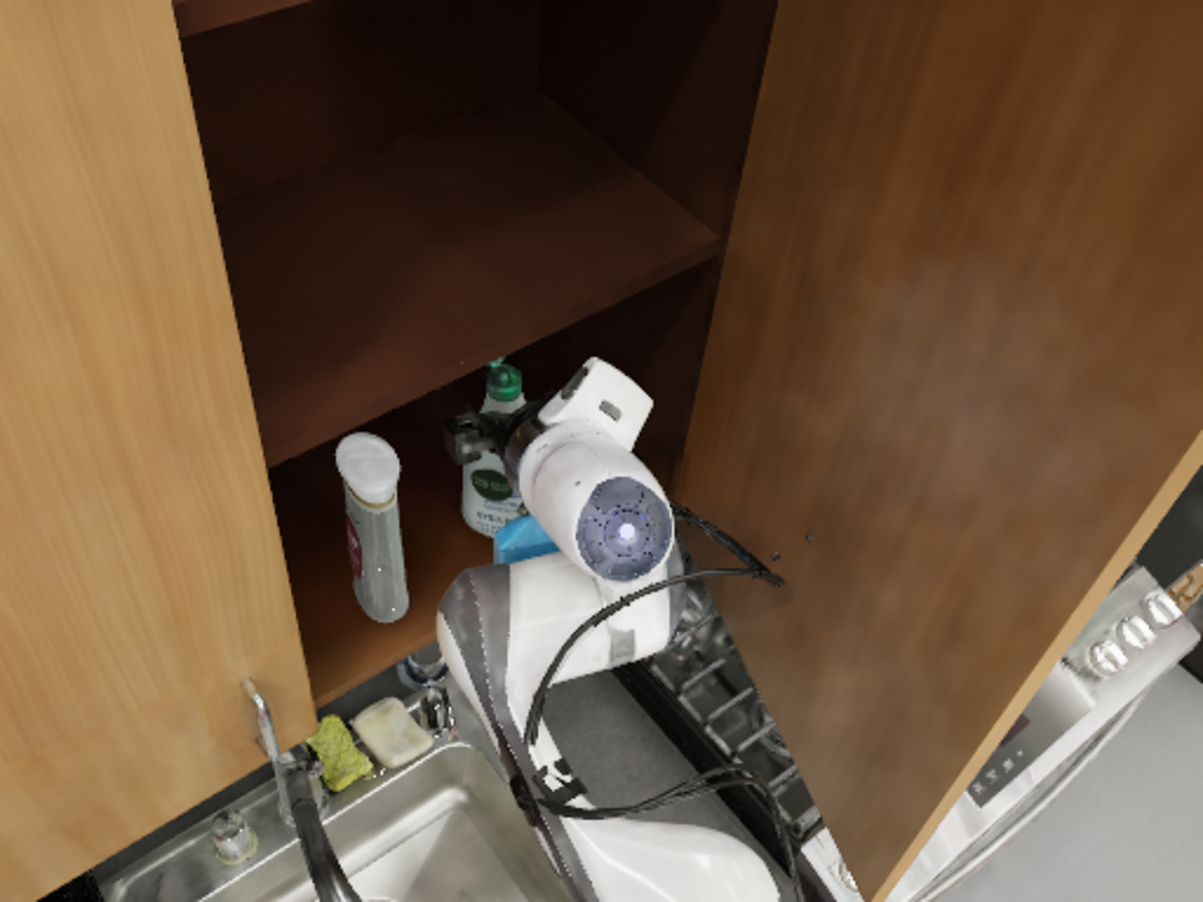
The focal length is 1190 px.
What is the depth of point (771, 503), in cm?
105.3
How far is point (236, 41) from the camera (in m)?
0.928
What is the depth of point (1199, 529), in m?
2.032
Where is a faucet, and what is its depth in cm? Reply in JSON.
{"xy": [318, 849], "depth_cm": 134.3}
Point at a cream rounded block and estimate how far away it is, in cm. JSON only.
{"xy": [391, 736], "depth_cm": 162.4}
